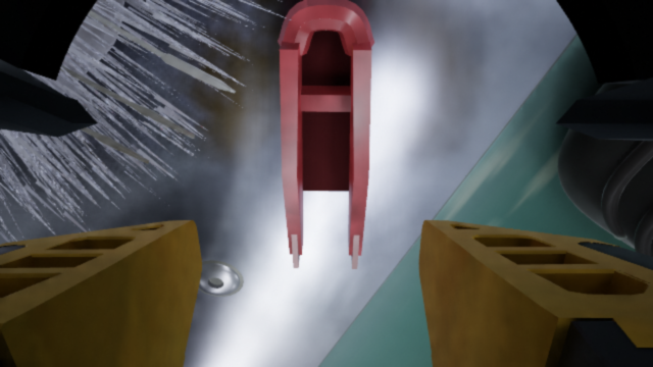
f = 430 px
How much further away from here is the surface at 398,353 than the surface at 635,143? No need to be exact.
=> 0.10 m more distance.
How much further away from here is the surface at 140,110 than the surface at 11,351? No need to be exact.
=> 0.04 m more distance.
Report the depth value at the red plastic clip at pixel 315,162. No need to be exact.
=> It's 0.11 m away.
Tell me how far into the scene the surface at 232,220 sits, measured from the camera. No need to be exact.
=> The depth is 0.13 m.
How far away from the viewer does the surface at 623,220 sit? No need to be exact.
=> It's roughly 0.11 m from the lens.
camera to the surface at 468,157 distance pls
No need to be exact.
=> 0.11 m, roughly.
